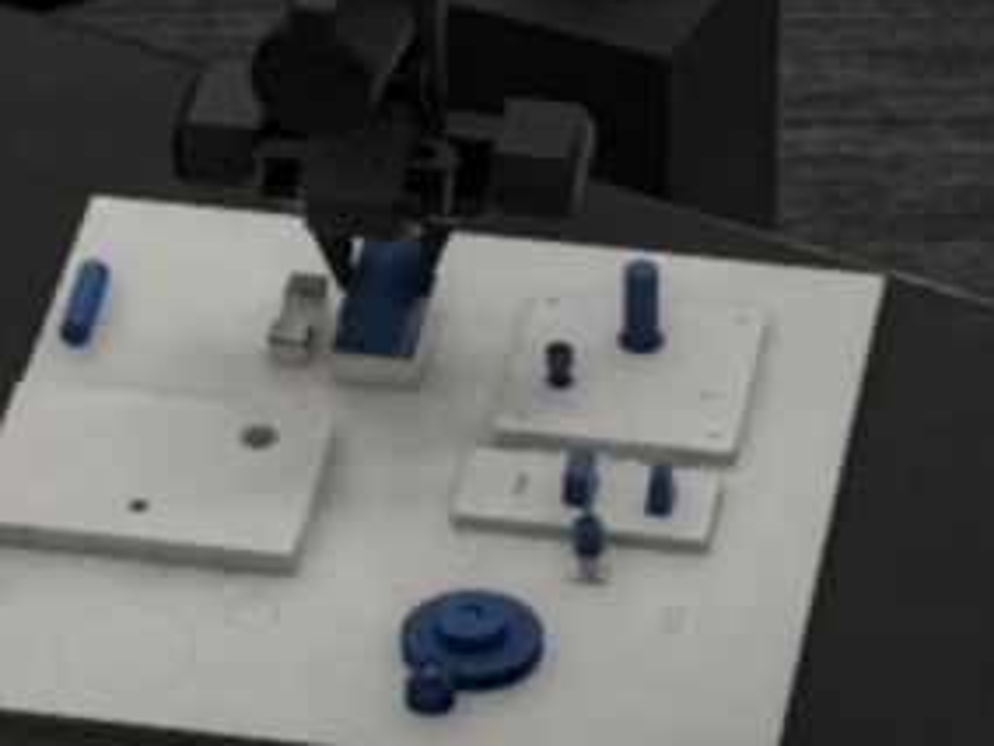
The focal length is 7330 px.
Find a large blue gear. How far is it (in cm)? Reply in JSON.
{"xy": [498, 632], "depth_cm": 323.2}
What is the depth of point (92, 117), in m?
3.603
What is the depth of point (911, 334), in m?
3.438
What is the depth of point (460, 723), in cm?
321.3
